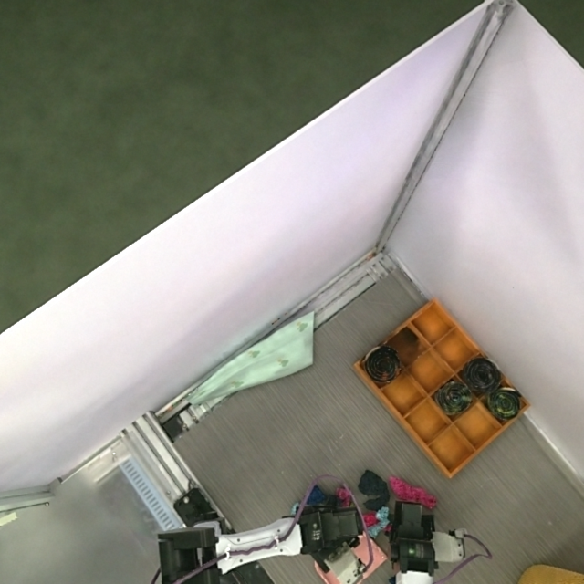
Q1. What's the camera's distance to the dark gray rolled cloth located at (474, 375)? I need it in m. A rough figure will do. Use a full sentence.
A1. The distance between the lens and the dark gray rolled cloth located at (474, 375) is 1.5 m.

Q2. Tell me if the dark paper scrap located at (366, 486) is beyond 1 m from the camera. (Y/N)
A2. Y.

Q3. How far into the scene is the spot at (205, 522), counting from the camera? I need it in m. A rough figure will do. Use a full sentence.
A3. From the lens, the spot at (205, 522) is about 1.4 m away.

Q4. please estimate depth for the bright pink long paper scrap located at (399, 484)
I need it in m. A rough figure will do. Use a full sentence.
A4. The bright pink long paper scrap located at (399, 484) appears at a camera distance of 1.5 m.

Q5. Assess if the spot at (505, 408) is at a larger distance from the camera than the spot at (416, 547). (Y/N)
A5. Y.

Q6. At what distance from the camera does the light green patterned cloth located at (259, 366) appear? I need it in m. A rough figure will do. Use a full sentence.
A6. Measured from the camera, the light green patterned cloth located at (259, 366) is 1.5 m away.

